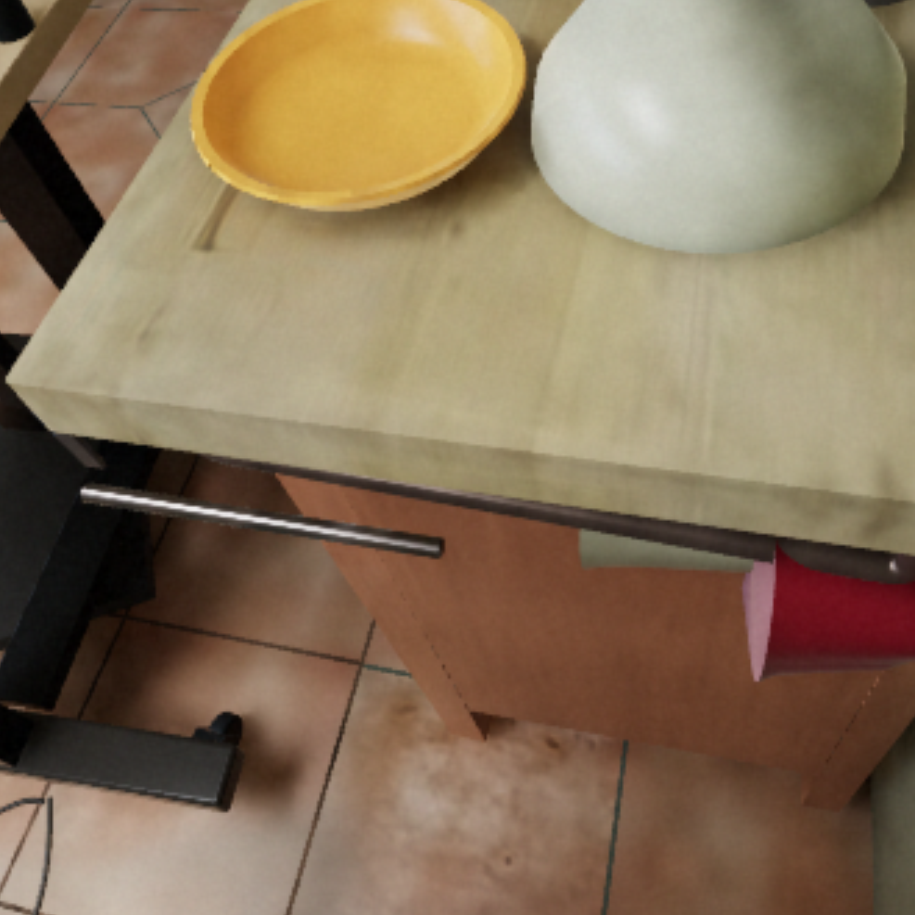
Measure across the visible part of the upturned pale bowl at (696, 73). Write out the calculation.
Actual size ≈ 17.4 cm
Edges: (533, 98), (905, 98)
Size in pixels = 905 − 533 = 372 px
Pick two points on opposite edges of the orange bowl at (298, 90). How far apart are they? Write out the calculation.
Actual size ≈ 18.0 cm
Edges: (194, 97), (522, 97)
Size in pixels = 522 − 194 = 328 px
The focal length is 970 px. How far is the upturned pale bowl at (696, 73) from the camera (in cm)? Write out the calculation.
Distance from the camera = focal length × actual size ÷ size in pixels = 970 × 17.4 ÷ 372 = 45.4 cm
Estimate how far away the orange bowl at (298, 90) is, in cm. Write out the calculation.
Distance from the camera = focal length × actual size ÷ size in pixels = 970 × 18.0 ÷ 328 = 53.2 cm
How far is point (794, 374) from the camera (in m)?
0.405
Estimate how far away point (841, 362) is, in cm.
40.5
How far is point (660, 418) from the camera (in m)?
0.400
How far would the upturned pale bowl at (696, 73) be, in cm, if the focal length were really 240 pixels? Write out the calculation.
Distance from the camera = focal length × actual size ÷ size in pixels = 240 × 17.4 ÷ 372 = 11.2 cm
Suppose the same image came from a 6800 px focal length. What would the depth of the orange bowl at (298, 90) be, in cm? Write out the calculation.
Distance from the camera = focal length × actual size ÷ size in pixels = 6800 × 18.0 ÷ 328 = 373.2 cm
